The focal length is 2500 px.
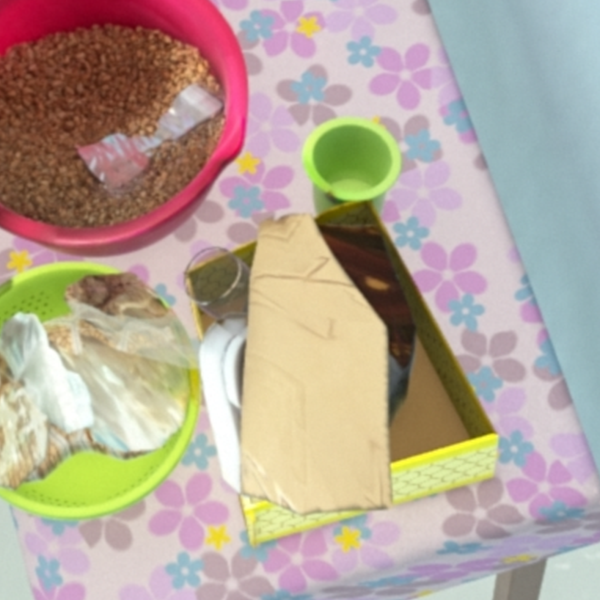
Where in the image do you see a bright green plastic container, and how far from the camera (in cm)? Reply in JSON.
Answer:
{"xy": [354, 151], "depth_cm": 336.5}

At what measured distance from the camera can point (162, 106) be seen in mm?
3395

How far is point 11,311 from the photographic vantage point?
331.5 cm

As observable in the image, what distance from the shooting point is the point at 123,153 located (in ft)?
10.982

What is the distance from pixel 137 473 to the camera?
3.282m

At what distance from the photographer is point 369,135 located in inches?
130.11

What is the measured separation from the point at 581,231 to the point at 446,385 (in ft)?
1.489

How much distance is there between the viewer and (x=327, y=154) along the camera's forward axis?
335.3 centimetres

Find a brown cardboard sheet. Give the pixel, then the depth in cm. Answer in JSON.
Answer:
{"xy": [319, 369], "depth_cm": 308.1}

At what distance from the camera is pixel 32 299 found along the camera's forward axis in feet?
10.889

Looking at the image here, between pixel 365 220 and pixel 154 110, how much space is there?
0.329 meters

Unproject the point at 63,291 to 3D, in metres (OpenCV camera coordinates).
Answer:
(-0.314, -0.012, 3.324)

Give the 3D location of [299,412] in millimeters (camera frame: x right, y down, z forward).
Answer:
(-1, 138, 3074)

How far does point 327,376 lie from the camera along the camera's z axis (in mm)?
3076
